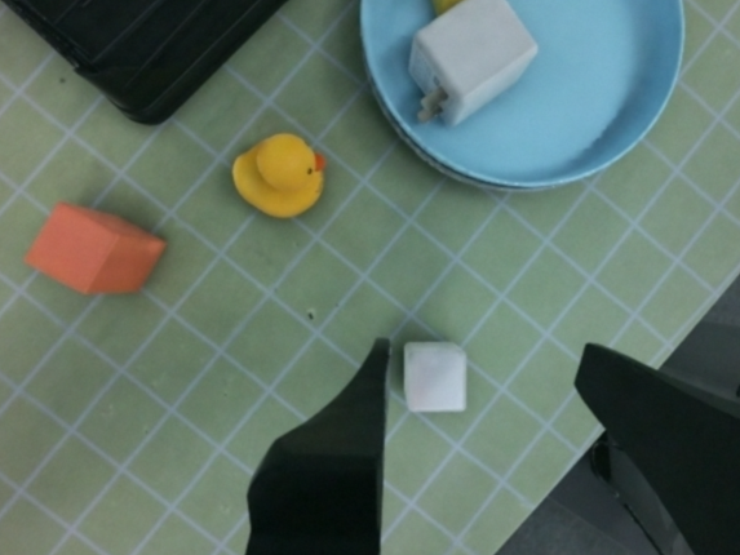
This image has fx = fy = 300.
[request] Quick one: is the small white cube at <439, 368> under 7 cm wide? True or false?
[reply] true
[request] How far away from the viewer does the small white cube at <439, 368> sit? (in cm)
[reply] roughly 16.5 cm
[request] I'm wondering how far the yellow rubber duck at <279, 160> is from the orange cube at <91, 242>. (in cm)
[reply] roughly 10.5 cm
[request] Along the viewing direction, how far away is the white box? (in cm)
[reply] roughly 15.3 cm
